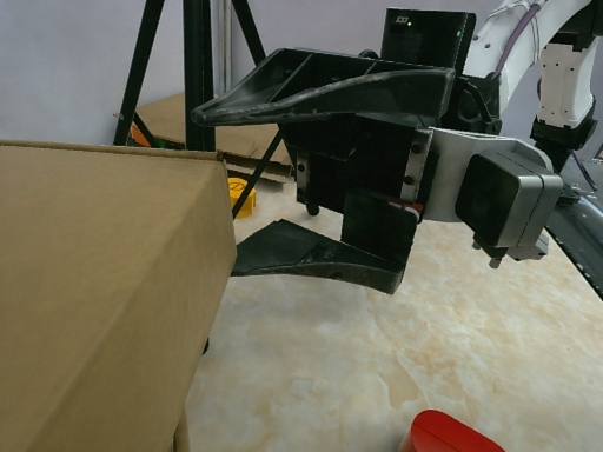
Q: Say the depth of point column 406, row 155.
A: 8.5 inches, roughly.
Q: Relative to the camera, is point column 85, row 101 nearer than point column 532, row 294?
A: no
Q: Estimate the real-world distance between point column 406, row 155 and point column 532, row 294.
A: That's roughly 11.7 inches.
